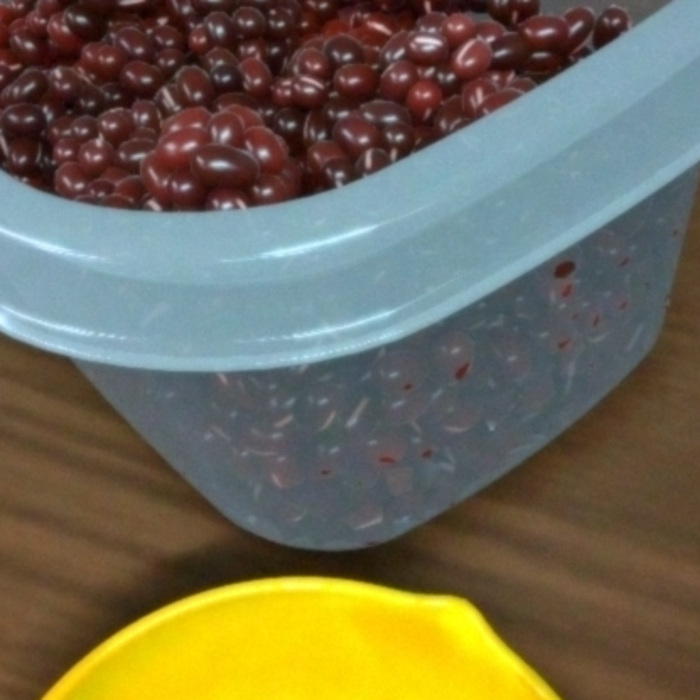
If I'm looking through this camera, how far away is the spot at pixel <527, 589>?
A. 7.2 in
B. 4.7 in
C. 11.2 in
A.

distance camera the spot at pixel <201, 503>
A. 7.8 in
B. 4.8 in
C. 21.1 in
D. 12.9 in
A.

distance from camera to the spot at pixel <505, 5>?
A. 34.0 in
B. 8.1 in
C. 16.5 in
B.

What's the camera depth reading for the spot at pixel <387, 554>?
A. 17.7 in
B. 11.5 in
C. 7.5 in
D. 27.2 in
C.

